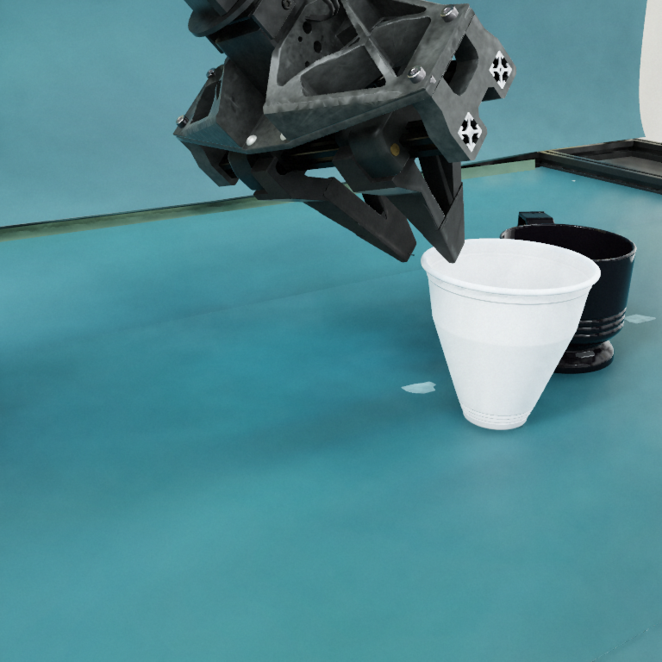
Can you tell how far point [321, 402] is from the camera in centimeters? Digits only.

45.3

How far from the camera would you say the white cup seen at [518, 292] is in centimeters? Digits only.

37.7

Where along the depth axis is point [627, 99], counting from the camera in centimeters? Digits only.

109.8

